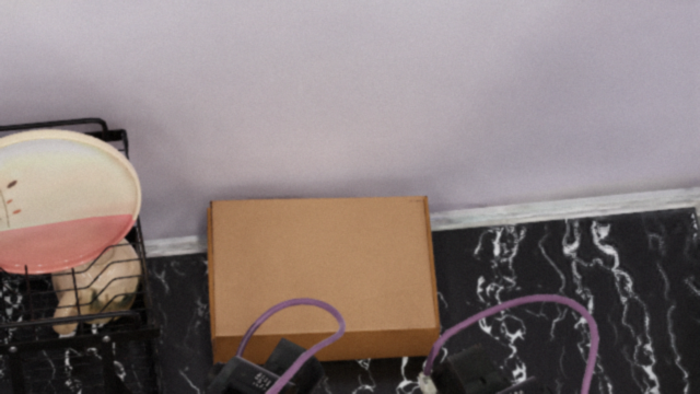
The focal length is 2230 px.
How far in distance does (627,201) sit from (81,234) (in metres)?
0.713

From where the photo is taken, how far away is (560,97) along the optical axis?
2.592 meters

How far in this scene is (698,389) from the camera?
257.2 cm

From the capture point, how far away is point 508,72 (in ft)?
8.316

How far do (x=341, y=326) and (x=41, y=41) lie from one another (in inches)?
17.66

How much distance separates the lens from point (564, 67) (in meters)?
2.542

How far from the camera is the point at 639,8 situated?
8.094 feet

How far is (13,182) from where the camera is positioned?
7.640 feet

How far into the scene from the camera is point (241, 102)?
250.9 cm

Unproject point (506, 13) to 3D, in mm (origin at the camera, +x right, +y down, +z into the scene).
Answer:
(172, -201, 2441)

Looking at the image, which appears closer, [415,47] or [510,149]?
[415,47]

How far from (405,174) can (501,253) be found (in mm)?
149

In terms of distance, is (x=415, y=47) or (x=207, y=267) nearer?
(x=415, y=47)

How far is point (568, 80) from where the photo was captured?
2.565 m

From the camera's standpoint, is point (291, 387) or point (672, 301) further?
point (672, 301)

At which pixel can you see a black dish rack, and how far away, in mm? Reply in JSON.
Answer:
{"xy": [49, 344], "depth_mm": 2307}

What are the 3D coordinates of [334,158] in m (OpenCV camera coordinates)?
(-0.019, -0.046, 2.630)

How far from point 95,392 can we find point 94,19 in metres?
0.462
